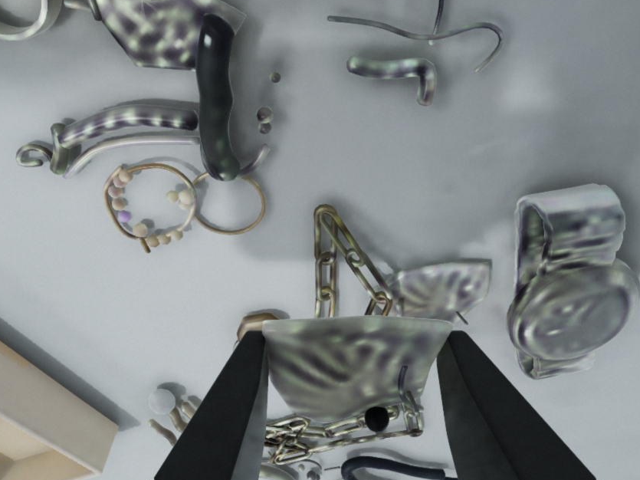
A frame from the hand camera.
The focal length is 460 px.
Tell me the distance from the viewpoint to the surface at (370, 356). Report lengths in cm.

around 9.5 cm

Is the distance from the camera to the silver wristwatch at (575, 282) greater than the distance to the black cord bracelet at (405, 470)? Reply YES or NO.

NO

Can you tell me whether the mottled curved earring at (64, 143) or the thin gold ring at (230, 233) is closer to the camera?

the mottled curved earring

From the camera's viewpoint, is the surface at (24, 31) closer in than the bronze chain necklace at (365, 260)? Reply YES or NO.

YES

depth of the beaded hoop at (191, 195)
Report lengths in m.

around 0.125 m

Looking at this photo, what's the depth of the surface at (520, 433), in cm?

around 7.2 cm

